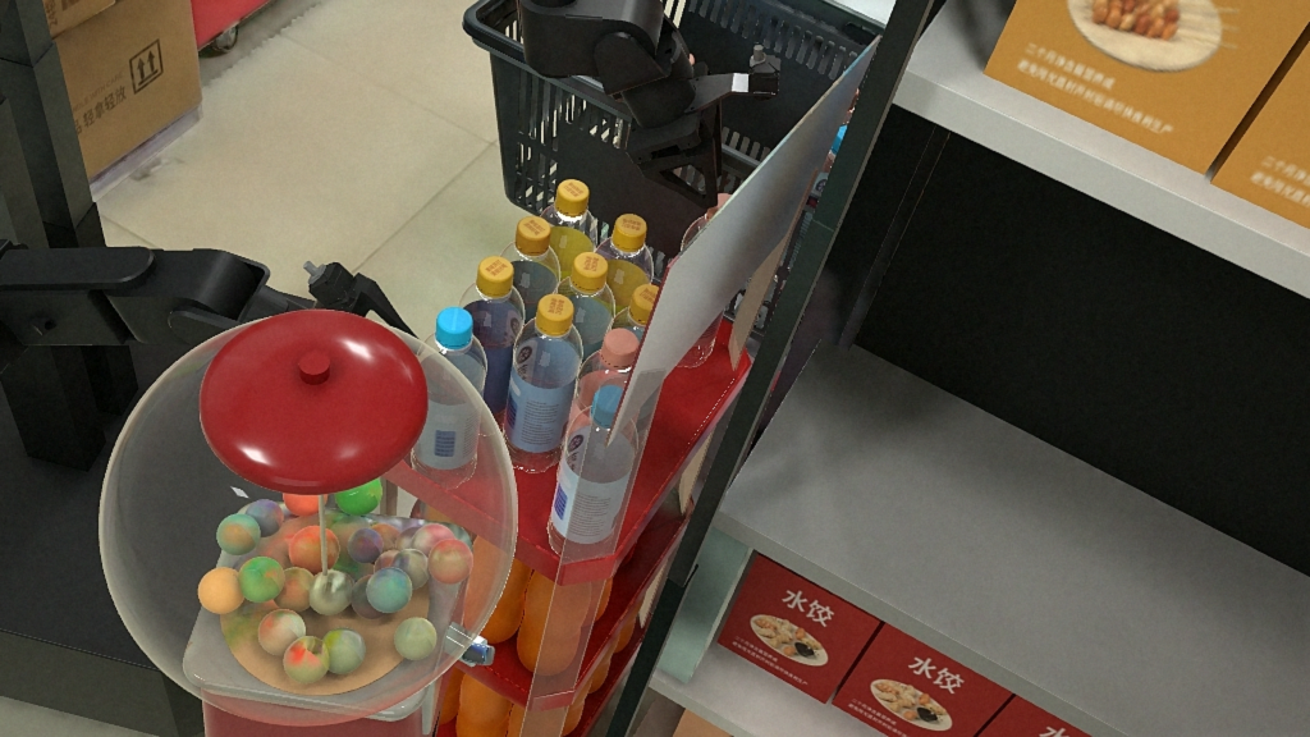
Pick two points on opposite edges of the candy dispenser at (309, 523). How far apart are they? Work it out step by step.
Actual size ≈ 23.1 cm
Opposite edges: (98, 523), (518, 523)
Size in pixels = 518 − 98 = 420 px
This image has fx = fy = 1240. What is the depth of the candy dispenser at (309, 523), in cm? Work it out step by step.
Depth = focal length × actual size / size in pixels = 1240 × 23.1 / 420 = 68.2 cm
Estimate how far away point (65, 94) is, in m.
1.305
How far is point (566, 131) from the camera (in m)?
1.277
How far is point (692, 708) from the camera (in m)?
1.312
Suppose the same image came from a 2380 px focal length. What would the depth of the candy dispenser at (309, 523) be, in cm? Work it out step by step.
Depth = focal length × actual size / size in pixels = 2380 × 23.1 / 420 = 130.9 cm
